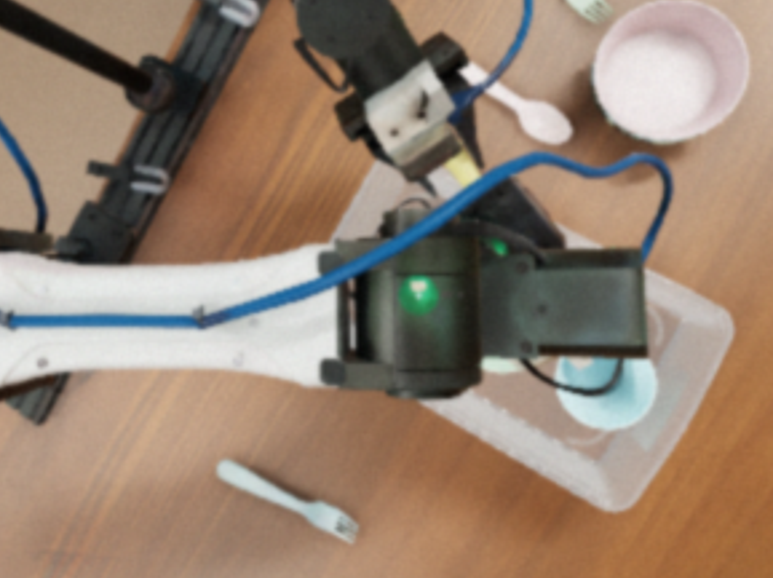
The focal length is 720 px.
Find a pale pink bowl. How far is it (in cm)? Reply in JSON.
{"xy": [680, 81], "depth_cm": 64.7}
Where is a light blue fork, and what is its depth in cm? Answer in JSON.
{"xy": [330, 515], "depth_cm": 72.6}
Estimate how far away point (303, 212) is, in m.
0.756
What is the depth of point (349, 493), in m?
0.726
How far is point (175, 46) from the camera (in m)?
0.807
